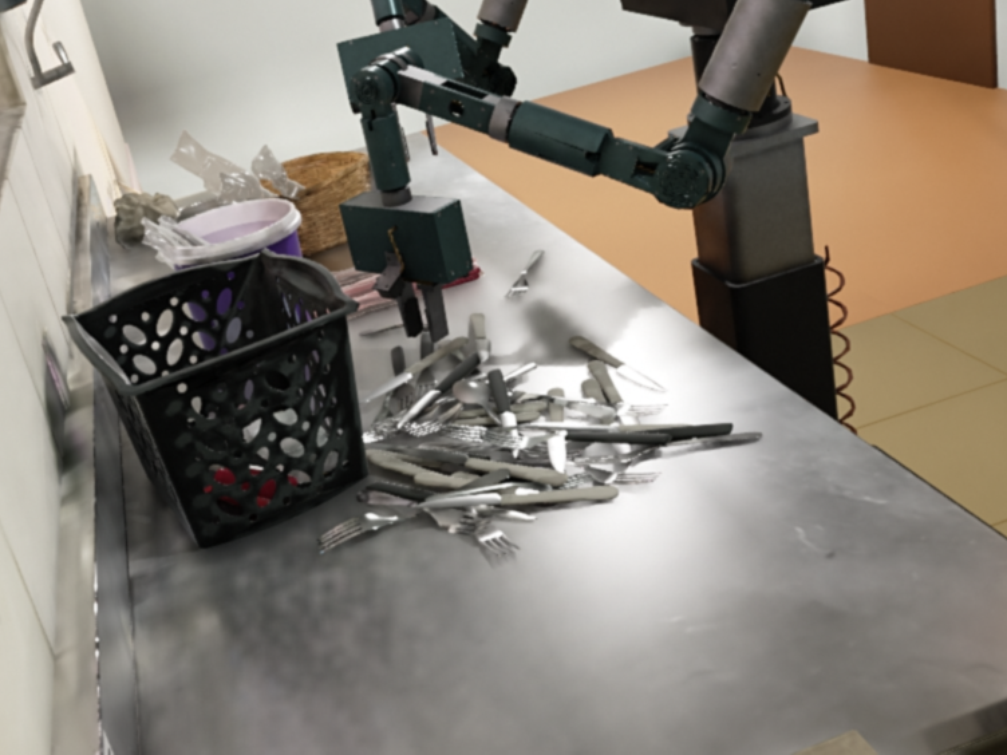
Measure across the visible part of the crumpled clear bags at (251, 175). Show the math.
True size ≈ 21.3 cm
Opposite edges: (170, 159), (301, 185)
Size in the image = √((301 - 170)² + (185 - 159)²) = 134 px
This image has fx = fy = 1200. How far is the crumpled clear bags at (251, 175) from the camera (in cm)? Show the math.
Depth = focal length × true size / size in the image = 1200 × 21.3 / 134 = 190.7 cm
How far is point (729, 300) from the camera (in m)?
1.622
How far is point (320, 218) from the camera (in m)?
1.883
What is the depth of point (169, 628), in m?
1.035
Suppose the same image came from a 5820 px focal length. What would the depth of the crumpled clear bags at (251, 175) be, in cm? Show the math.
Depth = focal length × true size / size in the image = 5820 × 21.3 / 134 = 925.1 cm
